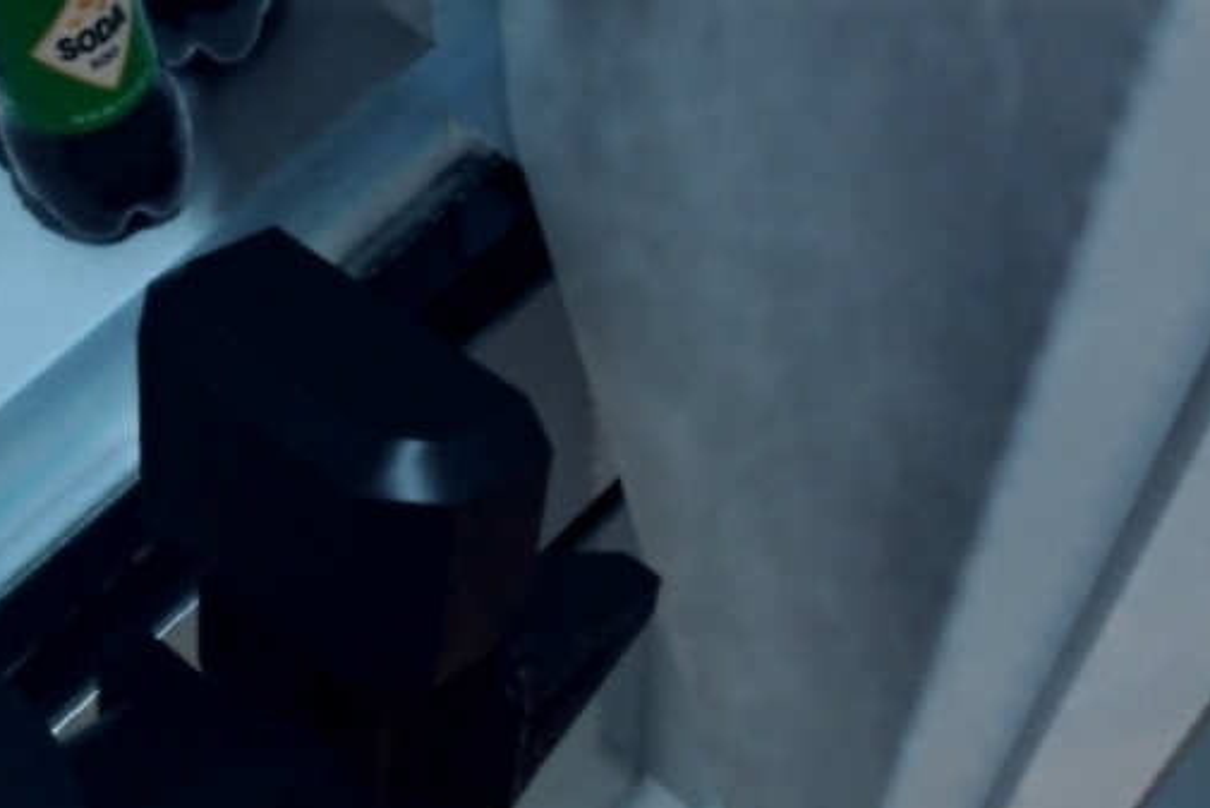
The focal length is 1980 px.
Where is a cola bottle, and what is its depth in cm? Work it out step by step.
Position in the image: (87, 164)
Endpoints: (0, 130), (168, 69)
Span in pixels = sqrt((168 - 0)^2 + (130 - 69)^2) = 179 px
True span ≈ 6.4 cm
Distance from the camera = focal length * true span / span in pixels = 1980 * 6.4 / 179 = 70.8 cm
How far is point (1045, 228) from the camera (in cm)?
25.8
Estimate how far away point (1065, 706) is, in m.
0.394
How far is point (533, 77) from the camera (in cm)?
71.0
